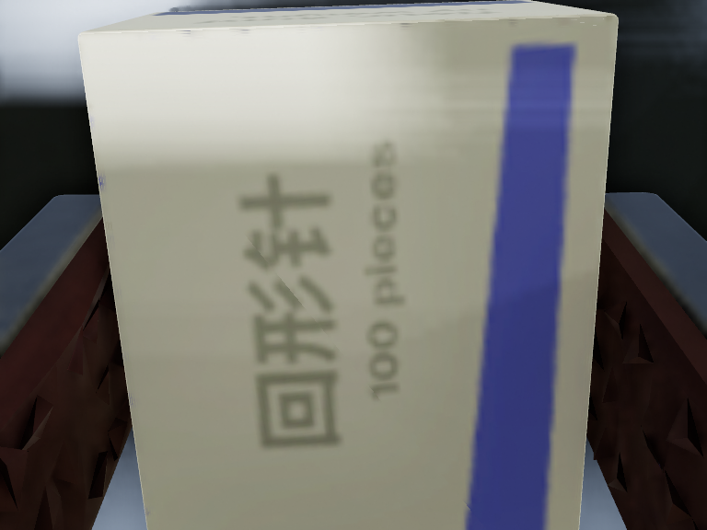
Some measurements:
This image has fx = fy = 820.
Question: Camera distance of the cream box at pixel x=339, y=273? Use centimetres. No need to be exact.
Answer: 6cm

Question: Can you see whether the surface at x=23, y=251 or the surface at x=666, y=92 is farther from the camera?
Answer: the surface at x=666, y=92

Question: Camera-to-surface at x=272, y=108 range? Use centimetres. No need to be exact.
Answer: 6cm

